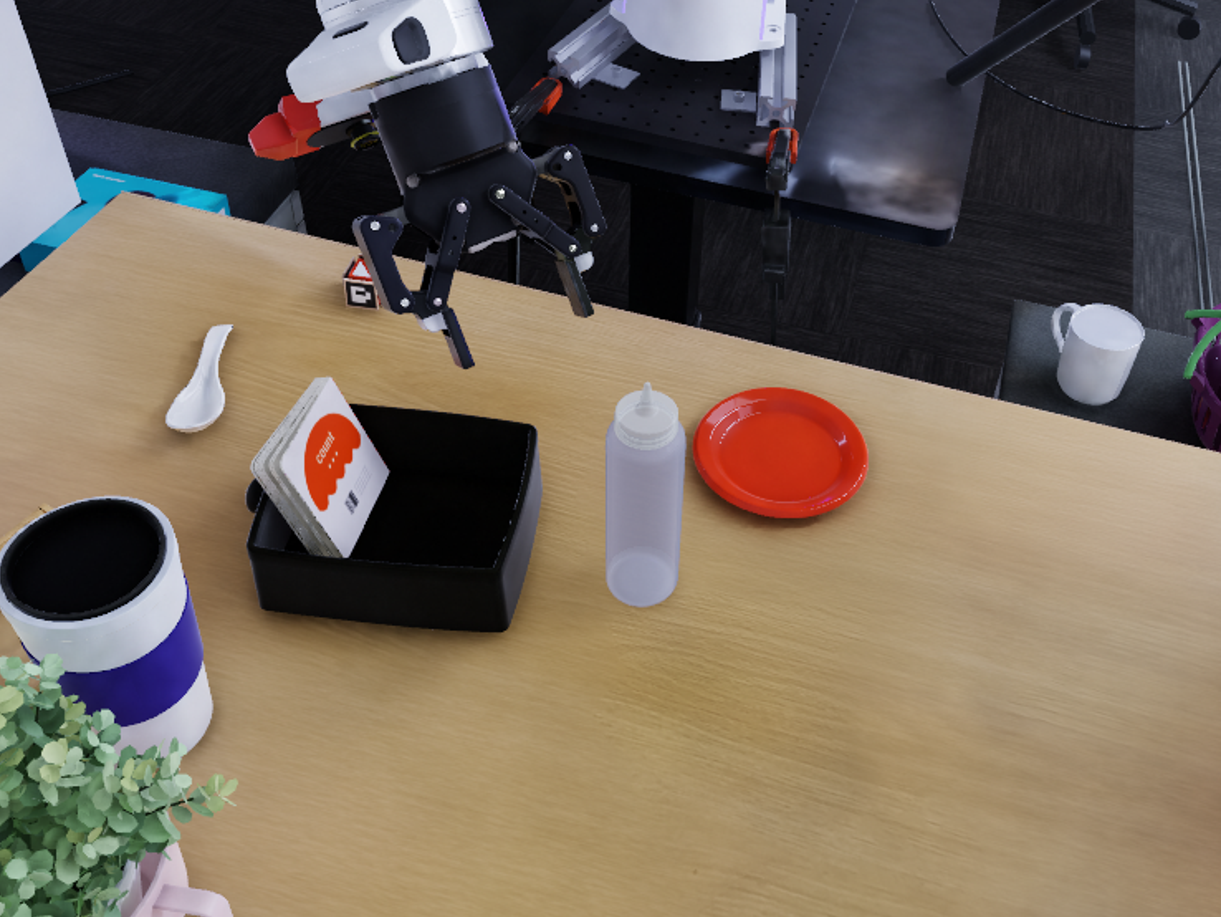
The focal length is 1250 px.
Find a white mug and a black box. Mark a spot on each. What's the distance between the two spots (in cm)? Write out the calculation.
White mug: pixel (1102, 355), depth ~ 120.6 cm
Black box: pixel (440, 542), depth ~ 89.1 cm
Gap across the image ~ 56.8 cm
Depth gap = 120.6 - 89.1 = 31.5 cm
Distance = sqrt(gap across the image**2 + depth gap**2) = sqrt(56.8**2 + 31.5**2) = 64.9 cm
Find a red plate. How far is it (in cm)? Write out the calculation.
Location: (803, 477)
Edge pixels: (693, 452), (868, 452)
Size in pixels = 868 - 693 = 175 px
Actual size ~ 13.7 cm
Depth = focal length * actual size / size in pixels = 1250 * 13.7 / 175 = 97.9 cm
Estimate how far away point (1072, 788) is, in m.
0.798
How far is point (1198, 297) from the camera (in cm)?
234.1
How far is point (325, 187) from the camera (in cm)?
234.2
